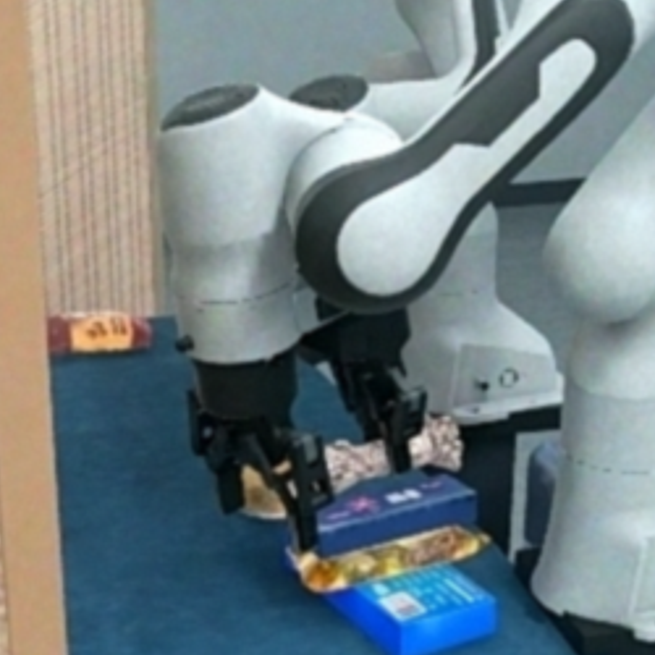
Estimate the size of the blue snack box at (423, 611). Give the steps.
True size ~ 11.8 cm
Opposite edges: (359, 627), (489, 596)
Size in the image = sqrt((489 - 359)**2 + (627 - 596)**2) = 134 px
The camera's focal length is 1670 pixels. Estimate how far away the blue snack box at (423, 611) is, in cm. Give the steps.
Depth = focal length * true size / size in the image = 1670 * 11.8 / 134 = 147.1 cm
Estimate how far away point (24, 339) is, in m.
0.721
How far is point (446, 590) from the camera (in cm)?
146.9
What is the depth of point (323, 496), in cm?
119.7
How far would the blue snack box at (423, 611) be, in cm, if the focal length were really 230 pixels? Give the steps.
Depth = focal length * true size / size in the image = 230 * 11.8 / 134 = 20.3 cm
